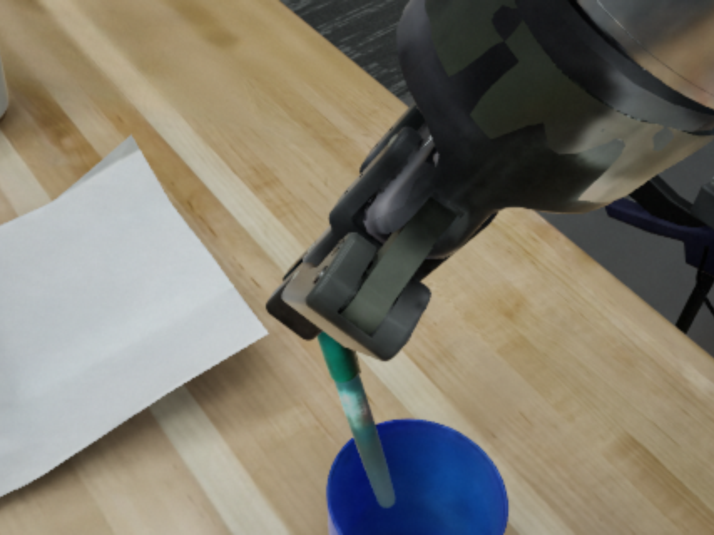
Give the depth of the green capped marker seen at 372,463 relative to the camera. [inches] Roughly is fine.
about 15in
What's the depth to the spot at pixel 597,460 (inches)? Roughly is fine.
about 21in
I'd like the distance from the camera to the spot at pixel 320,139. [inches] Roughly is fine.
about 29in
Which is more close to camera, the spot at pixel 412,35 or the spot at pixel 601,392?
the spot at pixel 412,35
